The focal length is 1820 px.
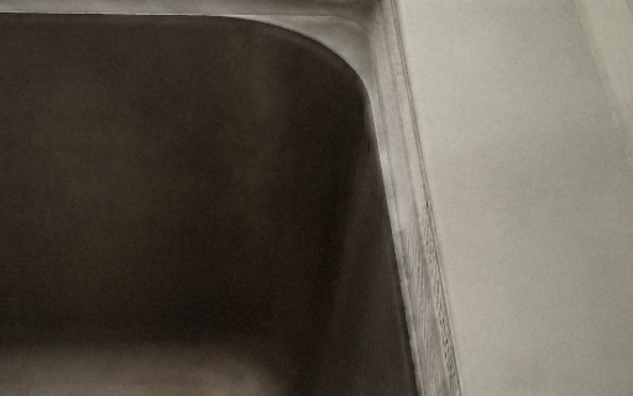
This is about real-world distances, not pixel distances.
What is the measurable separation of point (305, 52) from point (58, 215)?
0.472 ft

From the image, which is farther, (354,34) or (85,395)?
(85,395)

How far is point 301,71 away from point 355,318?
11.4 cm

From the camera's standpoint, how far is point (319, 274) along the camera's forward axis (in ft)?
2.657

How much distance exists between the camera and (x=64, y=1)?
30.41 inches

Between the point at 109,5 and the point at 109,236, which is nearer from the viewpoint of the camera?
the point at 109,5

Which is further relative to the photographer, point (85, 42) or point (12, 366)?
point (12, 366)

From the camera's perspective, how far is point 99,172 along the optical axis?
32.07 inches

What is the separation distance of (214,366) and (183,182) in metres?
0.102

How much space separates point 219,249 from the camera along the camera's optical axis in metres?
0.840

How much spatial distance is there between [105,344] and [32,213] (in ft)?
0.263

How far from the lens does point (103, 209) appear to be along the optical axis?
82.5cm

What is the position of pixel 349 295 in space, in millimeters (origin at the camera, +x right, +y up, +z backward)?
(13, -40, -749)

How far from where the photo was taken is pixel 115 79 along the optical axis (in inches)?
31.09

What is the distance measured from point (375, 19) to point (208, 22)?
0.236 feet

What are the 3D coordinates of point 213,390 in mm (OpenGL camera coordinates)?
(-49, -92, -868)

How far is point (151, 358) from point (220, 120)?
0.134 m

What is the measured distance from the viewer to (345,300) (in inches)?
29.89

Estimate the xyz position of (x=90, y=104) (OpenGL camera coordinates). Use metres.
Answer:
(-0.098, 0.041, -0.795)

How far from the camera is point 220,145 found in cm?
81.0

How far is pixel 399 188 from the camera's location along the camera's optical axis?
0.677 m
